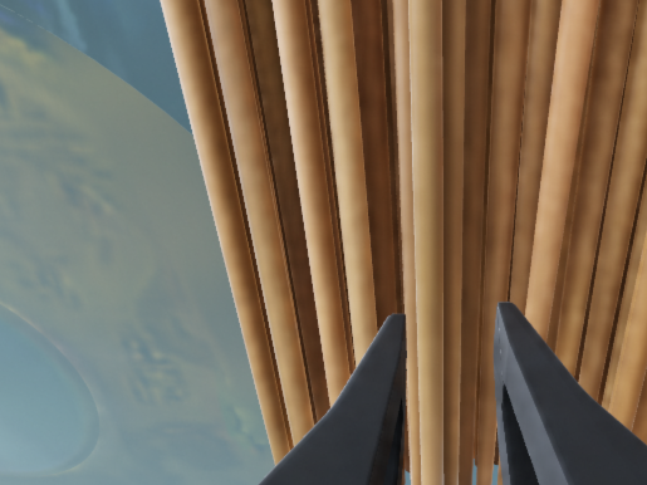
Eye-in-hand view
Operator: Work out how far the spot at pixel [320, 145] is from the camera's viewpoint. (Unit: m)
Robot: 0.133 meters.
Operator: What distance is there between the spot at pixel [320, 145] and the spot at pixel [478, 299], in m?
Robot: 0.060 meters.
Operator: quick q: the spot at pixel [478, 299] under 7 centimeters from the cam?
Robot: No.
